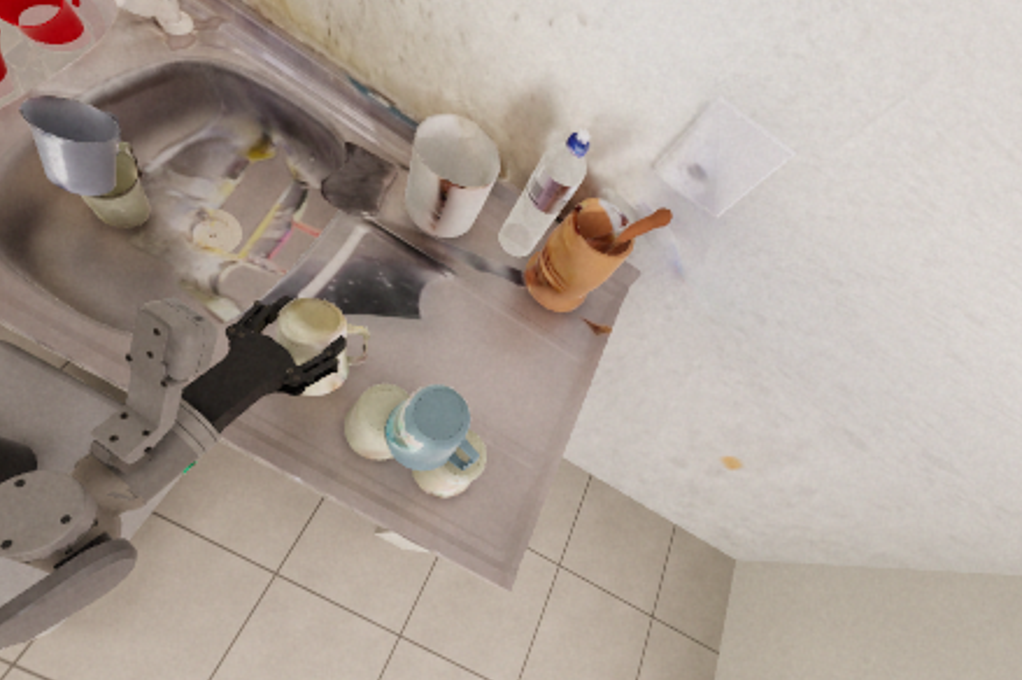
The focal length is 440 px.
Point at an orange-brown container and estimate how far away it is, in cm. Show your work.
Position in the image: (545, 275)
Edge pixels: (535, 299), (622, 212)
Span in pixels = √((622 - 535)² + (299 - 212)²) = 123 px
Real span ≈ 18.0 cm
Distance from the camera = focal length · real span / span in pixels = 440 · 18.0 / 123 = 64.4 cm
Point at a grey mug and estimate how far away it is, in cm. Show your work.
Position in the image: (73, 145)
Edge pixels: (63, 188), (72, 100)
Span in pixels = √((72 - 63)² + (188 - 100)²) = 88 px
Real span ≈ 10.9 cm
Distance from the camera = focal length · real span / span in pixels = 440 · 10.9 / 88 = 54.5 cm
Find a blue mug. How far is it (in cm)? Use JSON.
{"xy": [438, 418], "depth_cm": 44.4}
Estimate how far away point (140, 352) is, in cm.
29.5
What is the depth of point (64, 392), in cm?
99.8
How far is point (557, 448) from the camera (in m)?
0.656
